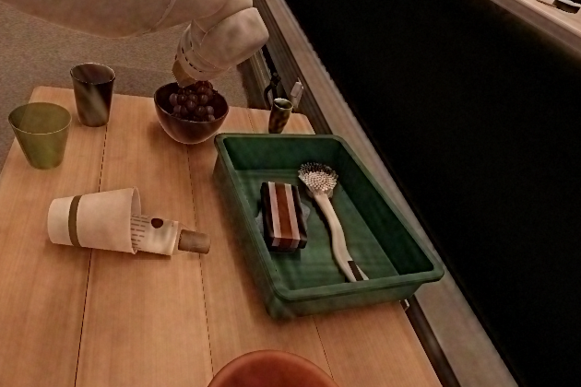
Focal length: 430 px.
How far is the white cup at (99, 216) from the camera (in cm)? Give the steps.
Physical size ≈ 10.8 cm
Edge pixels: (49, 211), (130, 219)
Apparent size = √((130 - 49)² + (219 - 211)²) = 81 px
Depth = focal length × physical size / apparent size = 430 × 10.8 / 81 = 57.3 cm
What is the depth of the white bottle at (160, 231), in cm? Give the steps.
Physical size ≈ 4.8 cm
Edge pixels: (156, 253), (163, 218)
Apparent size = √((163 - 156)² + (253 - 218)²) = 36 px
Depth = focal length × physical size / apparent size = 430 × 4.8 / 36 = 57.3 cm
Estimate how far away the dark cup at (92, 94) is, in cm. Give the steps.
Physical size ≈ 11.7 cm
Edge pixels: (92, 62), (92, 127)
Apparent size = 127 - 62 = 65 px
Depth = focal length × physical size / apparent size = 430 × 11.7 / 65 = 77.4 cm
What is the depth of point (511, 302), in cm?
66.4
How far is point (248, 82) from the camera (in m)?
2.053
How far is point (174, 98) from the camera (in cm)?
79.6
